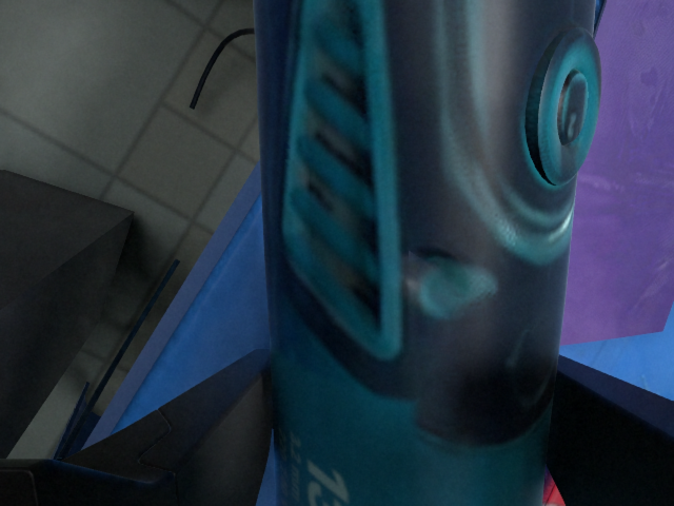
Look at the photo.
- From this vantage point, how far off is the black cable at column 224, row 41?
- 549 millimetres
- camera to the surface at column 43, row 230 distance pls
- 382 millimetres
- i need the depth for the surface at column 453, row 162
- 63 millimetres
